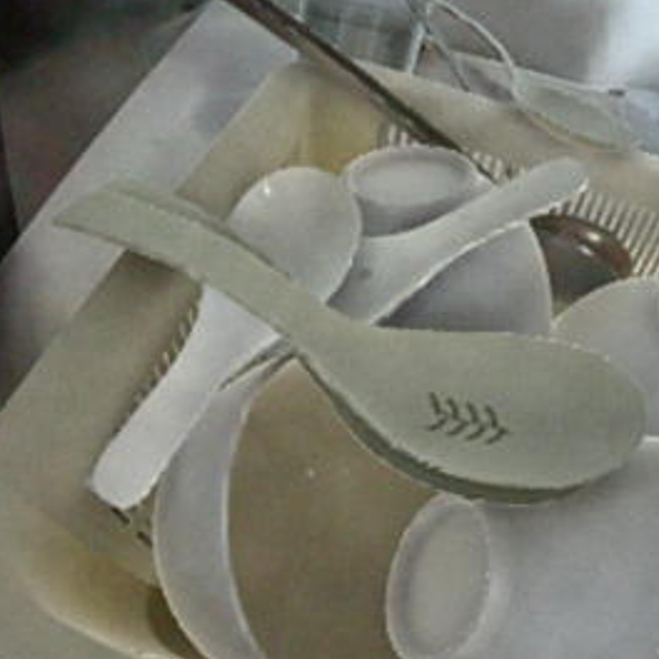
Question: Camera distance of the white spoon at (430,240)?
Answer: 19.4 cm

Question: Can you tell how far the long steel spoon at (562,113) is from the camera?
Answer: 27.2 cm

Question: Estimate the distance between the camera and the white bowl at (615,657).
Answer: 12.5 cm

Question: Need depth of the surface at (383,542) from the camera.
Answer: 22.9 cm

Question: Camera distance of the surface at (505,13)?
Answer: 49.5 cm

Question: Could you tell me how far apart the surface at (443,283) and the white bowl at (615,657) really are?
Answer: 12.7 cm

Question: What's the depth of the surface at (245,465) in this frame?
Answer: 21.8 cm

